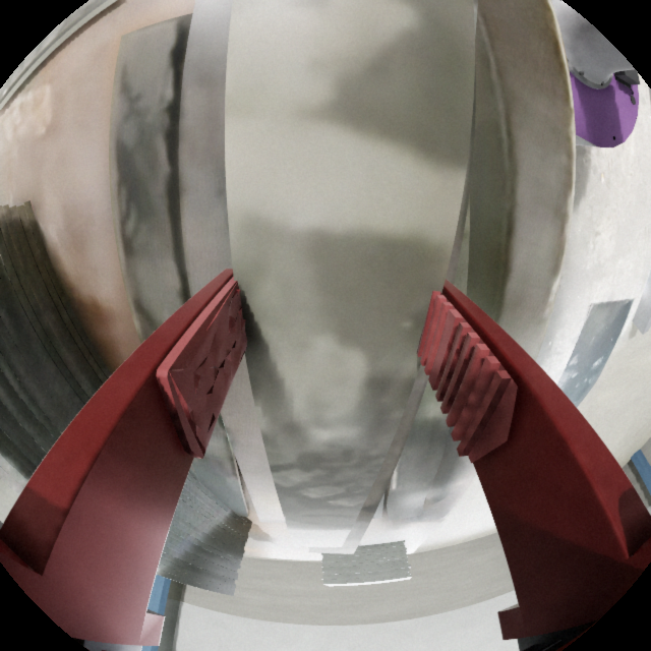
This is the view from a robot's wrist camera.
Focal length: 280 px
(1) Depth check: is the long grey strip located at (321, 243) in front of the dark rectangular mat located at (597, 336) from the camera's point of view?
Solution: Yep.
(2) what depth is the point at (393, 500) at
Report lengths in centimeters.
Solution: It's 28.1 centimetres away.
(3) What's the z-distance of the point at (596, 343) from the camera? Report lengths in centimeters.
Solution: 100.2 centimetres, roughly.
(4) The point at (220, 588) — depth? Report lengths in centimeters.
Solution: Estimated at 21.9 centimetres.
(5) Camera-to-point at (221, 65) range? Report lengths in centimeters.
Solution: Somewhere near 7.6 centimetres.
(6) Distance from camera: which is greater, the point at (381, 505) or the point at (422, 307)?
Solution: The point at (381, 505).
